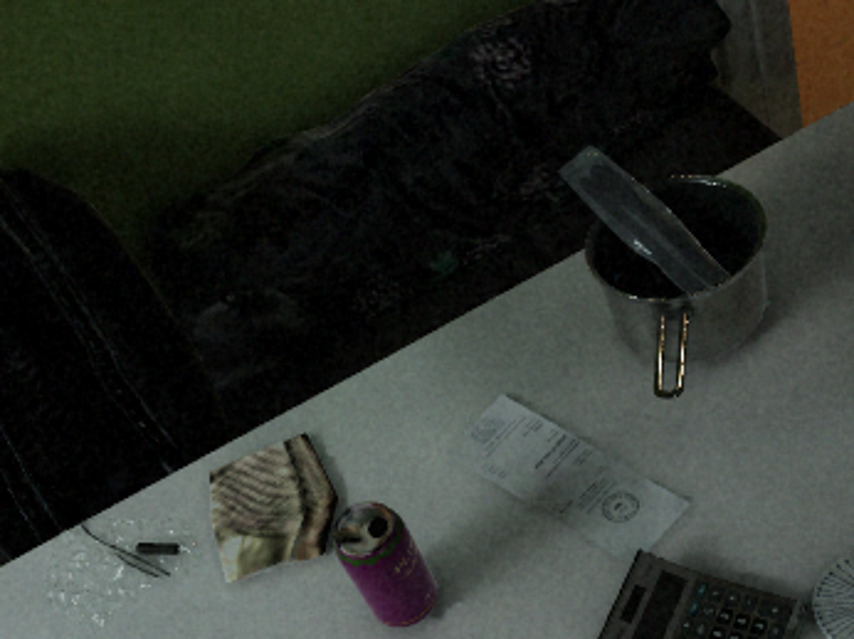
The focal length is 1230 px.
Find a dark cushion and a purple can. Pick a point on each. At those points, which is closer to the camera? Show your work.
Dark cushion: at (633, 48), depth: about 167.3 cm
Purple can: at (381, 561), depth: about 104.2 cm
Comparison: 104.2 < 167.3
Closer: purple can
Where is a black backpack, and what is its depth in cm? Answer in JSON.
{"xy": [13, 378], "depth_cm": 145.2}
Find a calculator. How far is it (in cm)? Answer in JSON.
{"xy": [707, 632], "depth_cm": 100.6}
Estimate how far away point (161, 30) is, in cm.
164.7
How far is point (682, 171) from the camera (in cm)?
171.2
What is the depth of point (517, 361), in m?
1.290
